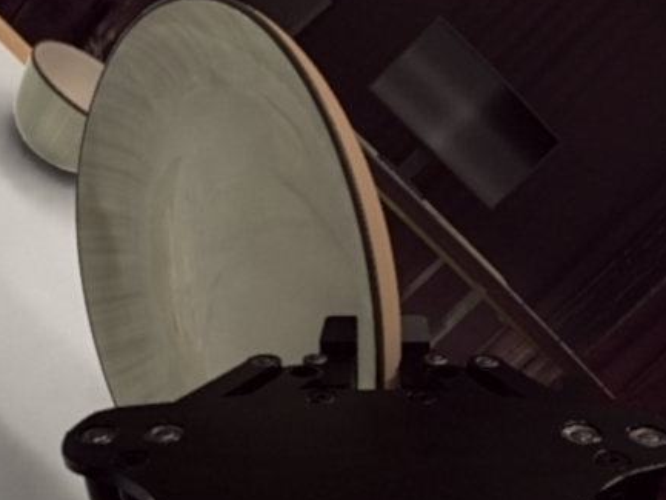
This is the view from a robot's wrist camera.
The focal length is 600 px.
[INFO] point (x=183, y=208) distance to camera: 21 cm
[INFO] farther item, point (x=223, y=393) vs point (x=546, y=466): point (x=223, y=393)
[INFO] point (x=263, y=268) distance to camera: 18 cm
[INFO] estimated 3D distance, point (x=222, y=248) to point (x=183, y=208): 3 cm
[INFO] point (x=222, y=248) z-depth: 19 cm
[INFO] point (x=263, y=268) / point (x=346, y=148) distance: 7 cm
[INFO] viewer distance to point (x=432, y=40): 169 cm
